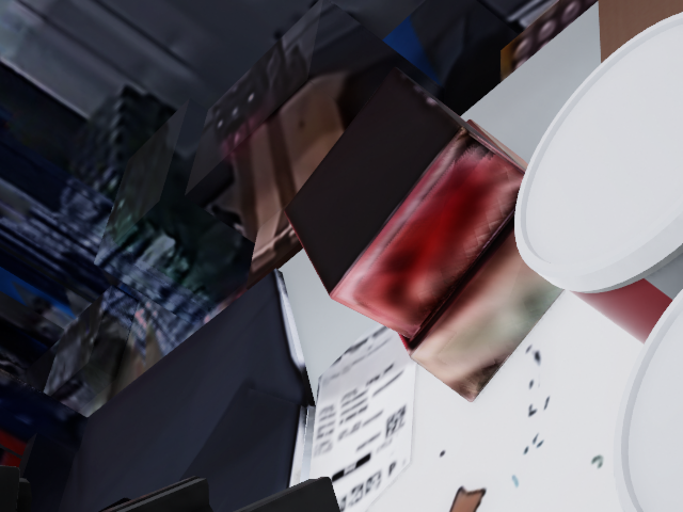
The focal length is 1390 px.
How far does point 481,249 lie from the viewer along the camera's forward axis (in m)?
0.993

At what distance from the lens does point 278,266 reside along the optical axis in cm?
274.7

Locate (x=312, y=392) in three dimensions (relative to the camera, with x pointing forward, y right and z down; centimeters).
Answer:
(124.4, -2.6, 12.2)

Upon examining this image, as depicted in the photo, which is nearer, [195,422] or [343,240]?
[343,240]

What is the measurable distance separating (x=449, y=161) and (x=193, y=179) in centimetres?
197.3

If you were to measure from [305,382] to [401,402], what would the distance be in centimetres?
17.2

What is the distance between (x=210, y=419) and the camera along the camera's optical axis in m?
1.372

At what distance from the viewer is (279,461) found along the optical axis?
3.887 ft

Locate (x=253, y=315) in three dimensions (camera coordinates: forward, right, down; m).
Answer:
(1.434, -0.091, 0.061)

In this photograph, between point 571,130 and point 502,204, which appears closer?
point 571,130

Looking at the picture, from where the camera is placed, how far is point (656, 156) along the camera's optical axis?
0.634 meters

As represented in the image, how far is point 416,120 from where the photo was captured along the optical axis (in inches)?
40.41

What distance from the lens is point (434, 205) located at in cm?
97.3

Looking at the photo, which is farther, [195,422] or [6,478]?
[195,422]

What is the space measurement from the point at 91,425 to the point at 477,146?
0.840 meters

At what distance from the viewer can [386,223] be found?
3.180ft

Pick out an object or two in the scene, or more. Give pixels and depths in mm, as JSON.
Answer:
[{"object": "black-topped red box", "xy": [380, 240], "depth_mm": 971}]

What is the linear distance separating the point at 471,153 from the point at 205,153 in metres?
2.011
